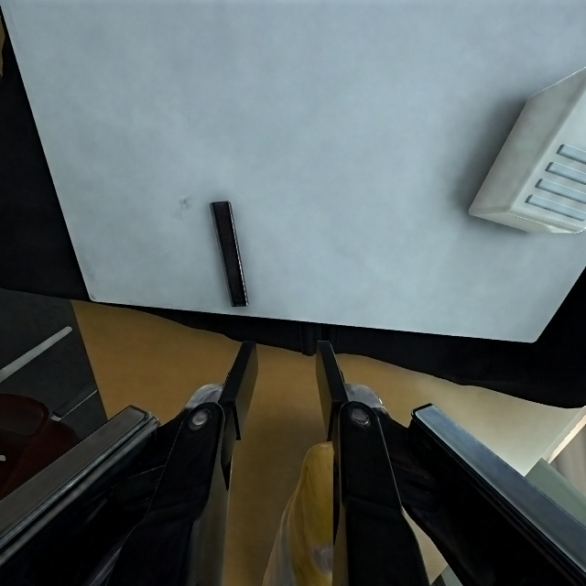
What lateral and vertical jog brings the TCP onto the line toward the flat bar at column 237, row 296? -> You'd go 3.0 cm to the left and 2.8 cm up.
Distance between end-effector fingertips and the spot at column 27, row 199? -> Estimated at 16.5 cm.
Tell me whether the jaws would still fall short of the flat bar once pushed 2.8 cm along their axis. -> No.
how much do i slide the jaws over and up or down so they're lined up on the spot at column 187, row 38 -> I'd say 4.0 cm to the left and 14.0 cm up.
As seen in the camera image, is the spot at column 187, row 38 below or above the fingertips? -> The spot at column 187, row 38 appears above the fingertips in the camera image.
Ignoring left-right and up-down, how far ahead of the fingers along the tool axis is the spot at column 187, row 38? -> The spot at column 187, row 38: 2.2 cm.
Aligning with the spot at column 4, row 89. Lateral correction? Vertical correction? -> That's 14.3 cm to the left and 13.3 cm up.
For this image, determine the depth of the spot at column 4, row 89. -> 9.0 cm from the camera.
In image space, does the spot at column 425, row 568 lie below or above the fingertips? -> The spot at column 425, row 568 appears below the fingertips in the image.
